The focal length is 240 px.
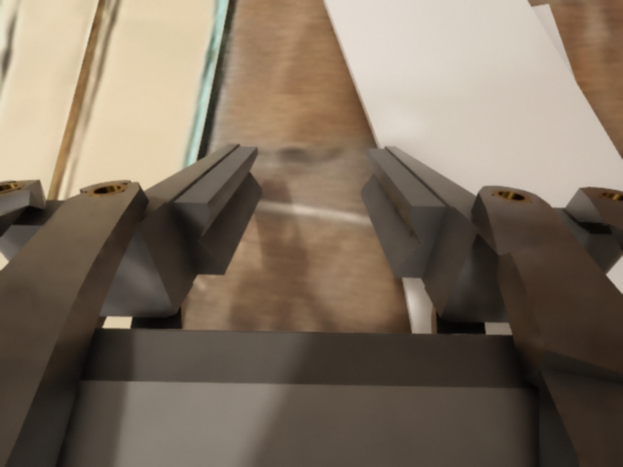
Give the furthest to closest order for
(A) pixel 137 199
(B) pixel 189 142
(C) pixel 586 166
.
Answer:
(B) pixel 189 142 → (C) pixel 586 166 → (A) pixel 137 199

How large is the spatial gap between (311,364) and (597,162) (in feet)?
0.45

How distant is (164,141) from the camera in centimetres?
13.8

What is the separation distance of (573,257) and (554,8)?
166mm

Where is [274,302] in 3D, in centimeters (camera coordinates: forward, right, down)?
(11.7, -1.8, 3.3)

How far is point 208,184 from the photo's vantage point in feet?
0.21

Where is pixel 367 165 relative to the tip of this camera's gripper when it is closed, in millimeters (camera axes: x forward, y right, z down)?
(12, 28, -6)

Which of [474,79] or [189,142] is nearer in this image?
[474,79]

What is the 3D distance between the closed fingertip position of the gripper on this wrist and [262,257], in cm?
4.9

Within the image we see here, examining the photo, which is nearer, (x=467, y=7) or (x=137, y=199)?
(x=137, y=199)

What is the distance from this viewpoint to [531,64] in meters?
0.10

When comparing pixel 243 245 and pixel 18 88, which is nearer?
pixel 243 245

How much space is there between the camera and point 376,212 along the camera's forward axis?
8.7cm

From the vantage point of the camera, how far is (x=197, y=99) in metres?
0.14

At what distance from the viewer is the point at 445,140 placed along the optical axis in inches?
4.14

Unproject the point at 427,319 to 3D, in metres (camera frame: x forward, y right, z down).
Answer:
(0.099, 0.048, 0.035)

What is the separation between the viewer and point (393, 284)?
0.11 meters

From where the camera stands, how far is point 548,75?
10.2 cm

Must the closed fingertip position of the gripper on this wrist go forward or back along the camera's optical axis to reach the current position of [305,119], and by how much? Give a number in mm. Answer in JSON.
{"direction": "forward", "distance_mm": 22}

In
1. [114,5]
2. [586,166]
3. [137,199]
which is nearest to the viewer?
[137,199]

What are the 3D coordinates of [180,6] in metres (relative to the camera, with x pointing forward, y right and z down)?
(0.153, -0.083, -0.143)

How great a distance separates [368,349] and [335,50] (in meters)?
0.16

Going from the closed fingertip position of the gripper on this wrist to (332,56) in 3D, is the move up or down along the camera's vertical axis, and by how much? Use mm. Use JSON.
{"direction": "up", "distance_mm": 69}

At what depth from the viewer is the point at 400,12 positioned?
0.12m

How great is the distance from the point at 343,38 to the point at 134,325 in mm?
147

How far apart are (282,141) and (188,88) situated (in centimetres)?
6.8

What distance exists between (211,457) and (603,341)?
30mm
